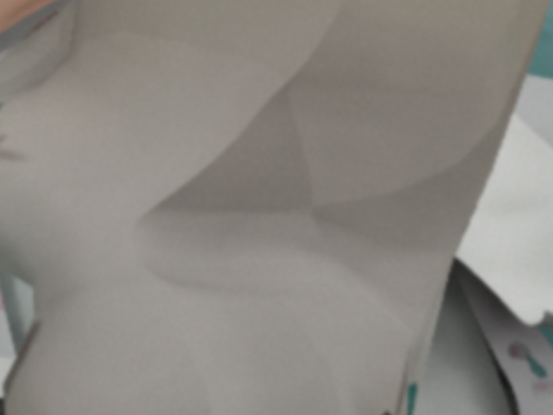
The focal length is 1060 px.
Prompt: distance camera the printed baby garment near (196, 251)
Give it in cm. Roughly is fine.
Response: Depth: 11 cm.

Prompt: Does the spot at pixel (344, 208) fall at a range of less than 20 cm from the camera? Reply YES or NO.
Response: YES

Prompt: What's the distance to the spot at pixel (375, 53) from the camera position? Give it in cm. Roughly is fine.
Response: I'd estimate 10 cm.

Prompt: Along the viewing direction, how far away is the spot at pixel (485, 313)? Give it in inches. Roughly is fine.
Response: The camera is 13 in from the spot at pixel (485, 313).

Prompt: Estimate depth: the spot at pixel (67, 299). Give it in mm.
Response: It's roughly 101 mm from the lens.

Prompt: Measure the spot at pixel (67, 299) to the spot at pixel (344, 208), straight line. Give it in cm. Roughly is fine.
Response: Approximately 3 cm.

